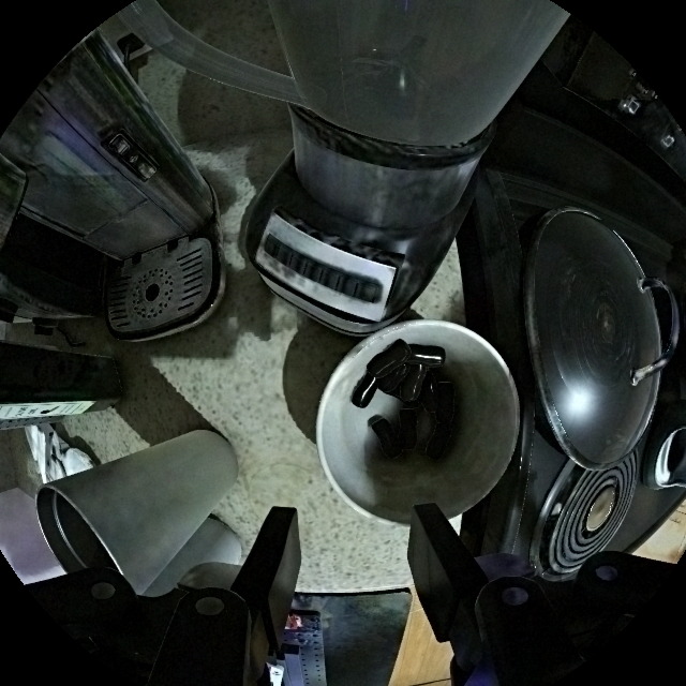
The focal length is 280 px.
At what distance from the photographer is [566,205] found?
226 mm

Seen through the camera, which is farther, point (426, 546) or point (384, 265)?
point (384, 265)

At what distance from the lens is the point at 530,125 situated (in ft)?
0.481

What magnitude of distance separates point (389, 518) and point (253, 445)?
0.490 ft

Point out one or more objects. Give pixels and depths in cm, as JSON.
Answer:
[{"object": "pot lid", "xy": [605, 398], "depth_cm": 17.0}, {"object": "steel tumbler", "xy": [89, 518], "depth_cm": 6.7}, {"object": "blender", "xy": [322, 256], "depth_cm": 17.5}]

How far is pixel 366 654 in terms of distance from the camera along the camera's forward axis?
0.275 metres

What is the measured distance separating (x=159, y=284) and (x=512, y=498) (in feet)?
1.356

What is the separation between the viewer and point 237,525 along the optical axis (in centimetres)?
24.3

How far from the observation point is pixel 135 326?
0.241 m

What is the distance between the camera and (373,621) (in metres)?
0.287

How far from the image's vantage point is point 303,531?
0.802ft

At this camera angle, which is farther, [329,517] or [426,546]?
[329,517]

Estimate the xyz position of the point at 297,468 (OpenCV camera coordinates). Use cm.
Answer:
(-4.5, 12.5, 25.1)

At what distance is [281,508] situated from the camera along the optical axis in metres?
0.065

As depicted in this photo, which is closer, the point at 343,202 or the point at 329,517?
the point at 343,202

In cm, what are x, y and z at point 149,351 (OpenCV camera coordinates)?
(-21.9, 0.9, 26.0)

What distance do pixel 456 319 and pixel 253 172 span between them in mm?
292

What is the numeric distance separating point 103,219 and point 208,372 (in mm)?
190
